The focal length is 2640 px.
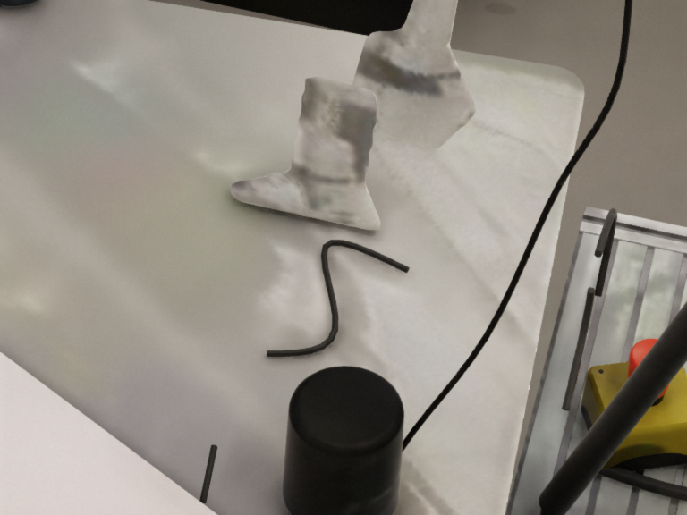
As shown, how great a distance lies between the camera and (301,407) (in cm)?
177.1

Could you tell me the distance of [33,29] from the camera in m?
2.164

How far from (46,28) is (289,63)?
202 mm

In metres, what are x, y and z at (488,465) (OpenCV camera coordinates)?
(0.103, 0.147, 1.874)

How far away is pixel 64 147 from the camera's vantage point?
2073 mm

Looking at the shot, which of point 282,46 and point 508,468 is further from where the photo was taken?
point 282,46

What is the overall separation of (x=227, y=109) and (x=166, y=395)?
0.301 metres

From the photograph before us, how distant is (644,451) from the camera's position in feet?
6.514

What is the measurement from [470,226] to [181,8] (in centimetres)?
33.4

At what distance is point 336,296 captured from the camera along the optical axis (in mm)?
1977

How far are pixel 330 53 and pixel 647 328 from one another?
0.341 meters

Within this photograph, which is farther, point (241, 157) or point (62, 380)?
point (241, 157)

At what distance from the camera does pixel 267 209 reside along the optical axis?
203.6 centimetres

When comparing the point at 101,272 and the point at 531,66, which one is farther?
the point at 531,66

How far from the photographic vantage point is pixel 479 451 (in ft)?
6.175

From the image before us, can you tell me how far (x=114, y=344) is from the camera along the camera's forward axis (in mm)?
1936

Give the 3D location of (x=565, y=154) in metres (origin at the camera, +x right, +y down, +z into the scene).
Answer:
(0.176, -0.082, 2.091)
